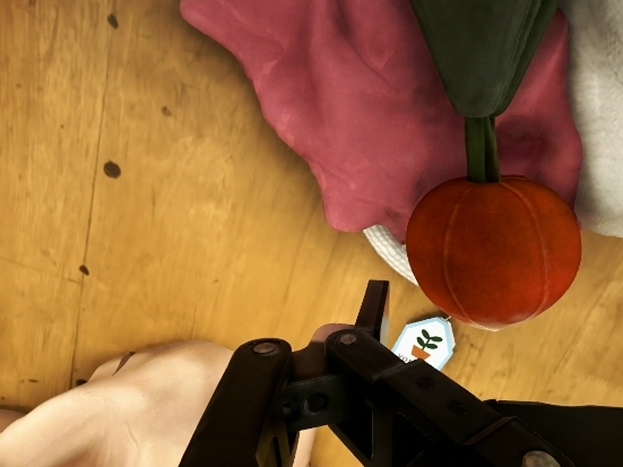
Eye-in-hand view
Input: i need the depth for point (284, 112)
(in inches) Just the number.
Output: 9
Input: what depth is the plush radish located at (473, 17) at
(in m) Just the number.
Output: 0.16
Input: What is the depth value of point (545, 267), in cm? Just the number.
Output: 17
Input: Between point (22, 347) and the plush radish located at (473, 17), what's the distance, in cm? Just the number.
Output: 35
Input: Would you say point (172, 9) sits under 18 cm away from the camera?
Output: nope
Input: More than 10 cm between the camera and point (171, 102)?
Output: yep
